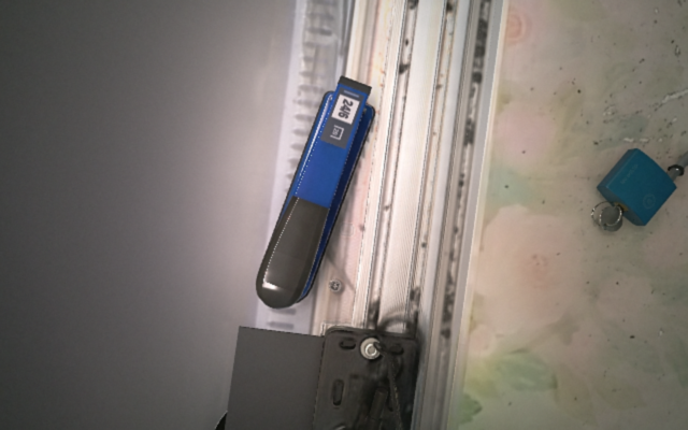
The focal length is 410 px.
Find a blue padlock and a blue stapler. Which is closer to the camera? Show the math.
Blue padlock: at (629, 182), depth ≈ 30.3 cm
Blue stapler: at (329, 175), depth ≈ 25.7 cm
Comparison: 25.7 < 30.3
Answer: blue stapler
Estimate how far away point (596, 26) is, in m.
0.322
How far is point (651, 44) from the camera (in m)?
0.323
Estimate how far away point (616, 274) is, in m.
0.319
